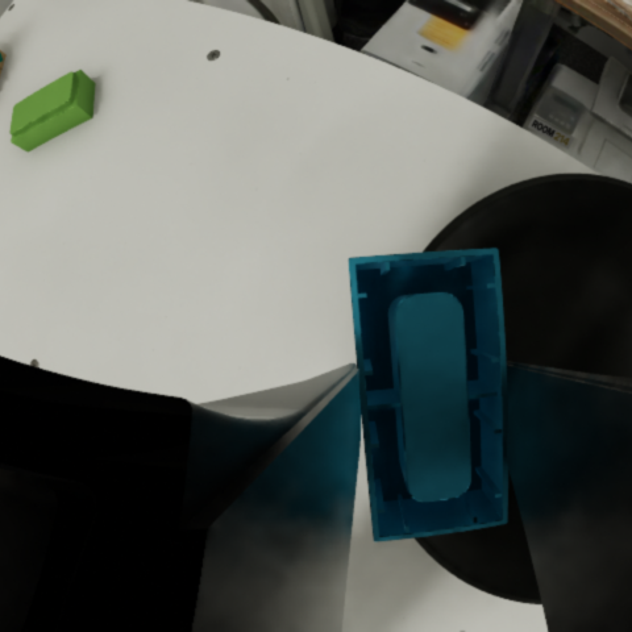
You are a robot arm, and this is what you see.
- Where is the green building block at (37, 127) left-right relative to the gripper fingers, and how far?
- left 23.4cm
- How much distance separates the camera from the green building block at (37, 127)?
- 20.8cm
